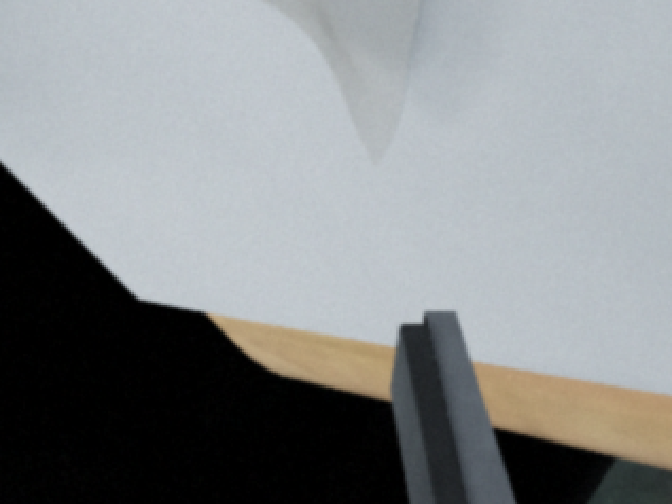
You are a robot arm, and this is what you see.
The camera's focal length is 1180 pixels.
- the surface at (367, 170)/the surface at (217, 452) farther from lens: the surface at (217, 452)
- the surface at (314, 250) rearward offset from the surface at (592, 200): 12.1 centimetres
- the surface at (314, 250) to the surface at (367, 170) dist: 7.3 centimetres
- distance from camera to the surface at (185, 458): 175.1 centimetres
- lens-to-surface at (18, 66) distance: 42.1 centimetres
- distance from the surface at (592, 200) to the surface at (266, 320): 23.2 centimetres
